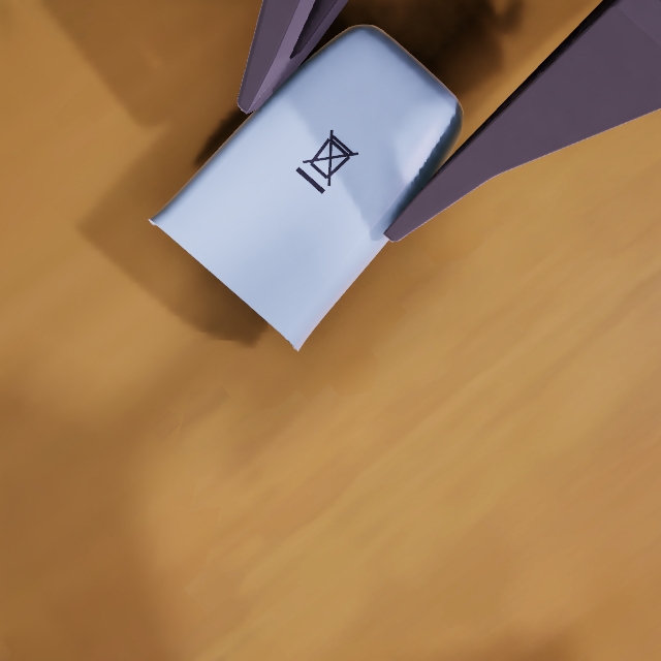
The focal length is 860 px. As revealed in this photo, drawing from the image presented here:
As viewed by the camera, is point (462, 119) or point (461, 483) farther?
point (461, 483)

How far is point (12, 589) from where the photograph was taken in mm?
219

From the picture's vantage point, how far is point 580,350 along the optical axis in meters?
0.228

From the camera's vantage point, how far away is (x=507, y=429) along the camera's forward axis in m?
0.227

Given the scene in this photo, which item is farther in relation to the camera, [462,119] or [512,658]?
[512,658]

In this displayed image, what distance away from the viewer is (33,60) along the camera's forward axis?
8.76 inches

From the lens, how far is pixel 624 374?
22.9cm

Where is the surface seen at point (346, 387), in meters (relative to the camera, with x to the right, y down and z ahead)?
(0.004, 0.015, 0.225)

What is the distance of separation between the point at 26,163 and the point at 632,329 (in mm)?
165

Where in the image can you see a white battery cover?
[259,220]

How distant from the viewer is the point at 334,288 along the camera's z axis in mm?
198

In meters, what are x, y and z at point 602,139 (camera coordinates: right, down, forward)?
(0.073, -0.051, 0.230)

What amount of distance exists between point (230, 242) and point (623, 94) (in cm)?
8.9

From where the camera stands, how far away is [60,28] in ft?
0.732

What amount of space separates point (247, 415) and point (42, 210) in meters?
0.075

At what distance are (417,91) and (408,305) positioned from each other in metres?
0.056

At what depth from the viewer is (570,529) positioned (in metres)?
0.227
